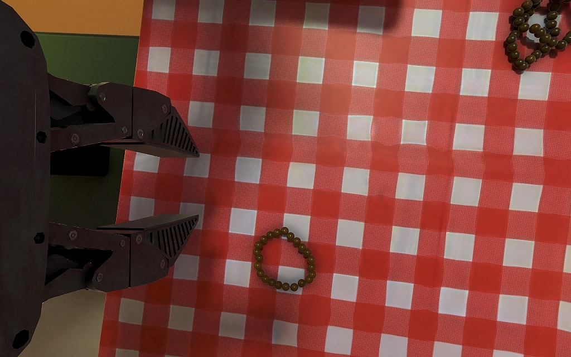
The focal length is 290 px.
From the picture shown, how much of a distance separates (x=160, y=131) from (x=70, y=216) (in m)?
0.761

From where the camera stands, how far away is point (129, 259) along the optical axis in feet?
0.418

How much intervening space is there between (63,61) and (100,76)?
107mm

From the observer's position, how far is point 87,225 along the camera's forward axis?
729 mm

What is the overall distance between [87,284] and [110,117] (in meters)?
0.065

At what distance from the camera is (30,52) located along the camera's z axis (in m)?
0.067

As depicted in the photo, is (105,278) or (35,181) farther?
(105,278)

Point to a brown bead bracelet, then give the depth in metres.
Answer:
[310, 259], 0.272 metres

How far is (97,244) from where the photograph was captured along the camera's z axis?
10.7 centimetres

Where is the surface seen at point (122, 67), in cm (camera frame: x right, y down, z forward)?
(-41.0, -27.9, 72.6)

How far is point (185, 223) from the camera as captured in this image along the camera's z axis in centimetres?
18.4

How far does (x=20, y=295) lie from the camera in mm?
65

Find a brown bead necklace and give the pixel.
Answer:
(523, 28)

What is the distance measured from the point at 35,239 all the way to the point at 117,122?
2.49 inches

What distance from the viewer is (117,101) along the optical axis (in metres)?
0.119

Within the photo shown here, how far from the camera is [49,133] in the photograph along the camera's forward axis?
2.84 inches

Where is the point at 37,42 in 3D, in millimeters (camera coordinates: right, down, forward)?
(-59, -33, 69)

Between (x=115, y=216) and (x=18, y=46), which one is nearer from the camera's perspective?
(x=18, y=46)

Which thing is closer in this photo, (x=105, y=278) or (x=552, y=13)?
(x=105, y=278)
